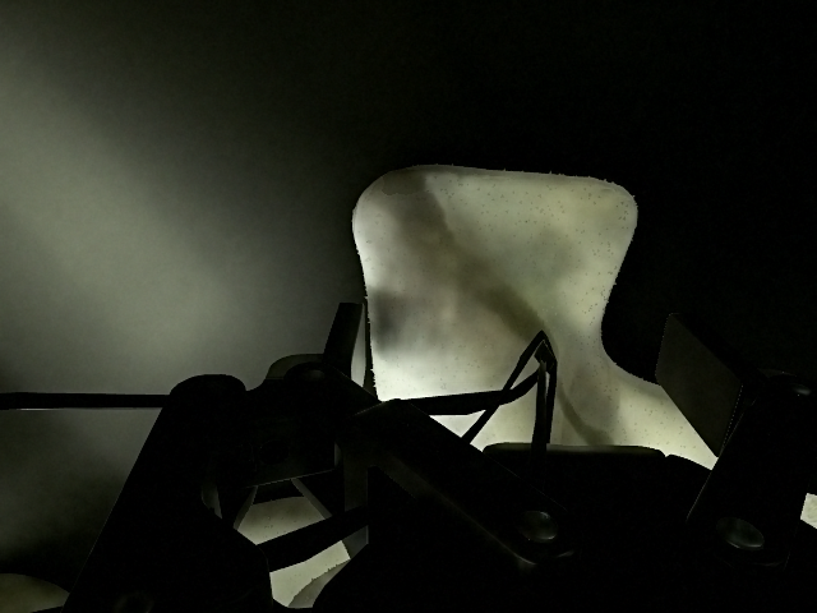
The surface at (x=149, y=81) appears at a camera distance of 16 cm.
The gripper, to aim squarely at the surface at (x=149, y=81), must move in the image up.
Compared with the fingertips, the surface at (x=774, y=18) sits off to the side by 7 cm to the right.
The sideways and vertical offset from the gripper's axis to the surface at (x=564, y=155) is 2 cm to the right and 5 cm up.
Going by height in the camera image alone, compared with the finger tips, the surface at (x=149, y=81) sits higher.
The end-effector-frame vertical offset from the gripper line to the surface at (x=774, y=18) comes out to 8 cm up.
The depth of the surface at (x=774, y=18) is 15 cm.
